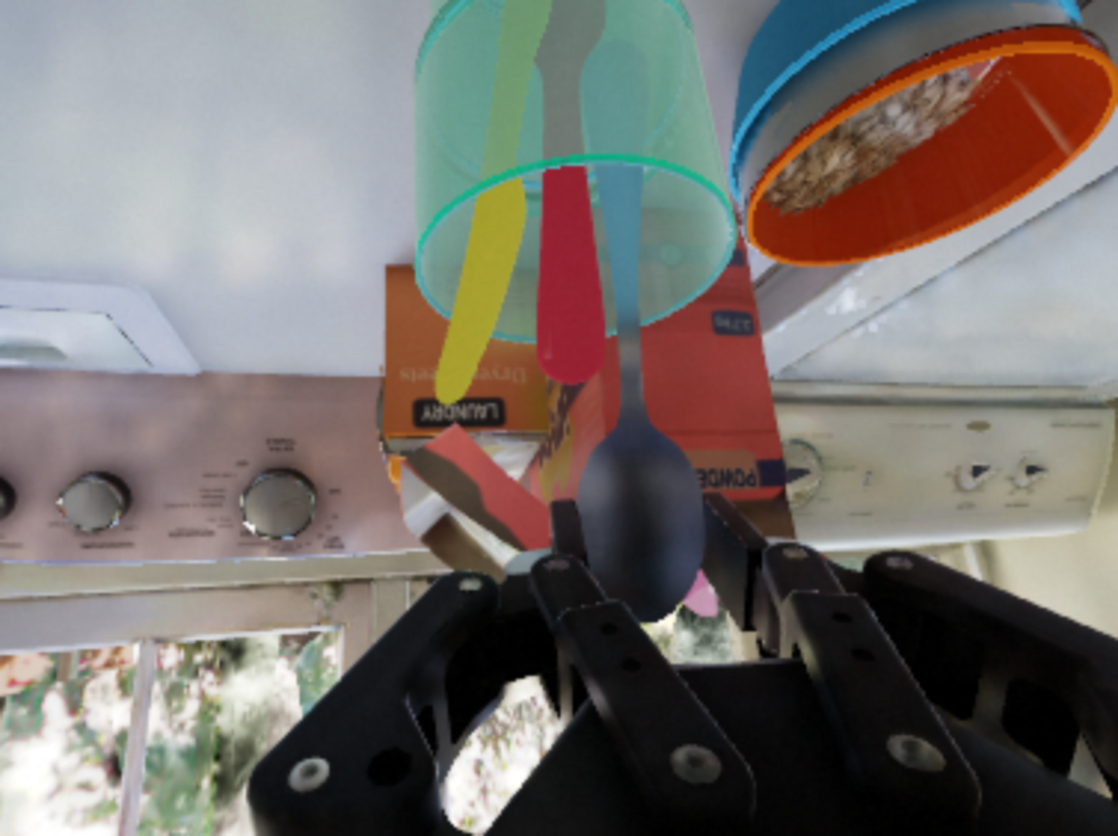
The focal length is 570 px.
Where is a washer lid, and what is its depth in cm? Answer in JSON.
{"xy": [1024, 300], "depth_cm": 49.1}
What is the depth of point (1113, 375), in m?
0.73
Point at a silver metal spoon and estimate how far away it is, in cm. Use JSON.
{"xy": [633, 463], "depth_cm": 17.2}
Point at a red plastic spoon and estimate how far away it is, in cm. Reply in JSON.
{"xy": [567, 297], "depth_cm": 18.8}
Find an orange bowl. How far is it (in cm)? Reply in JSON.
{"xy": [1039, 125], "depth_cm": 22.7}
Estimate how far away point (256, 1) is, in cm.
21.5
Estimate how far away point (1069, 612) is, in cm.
92.6
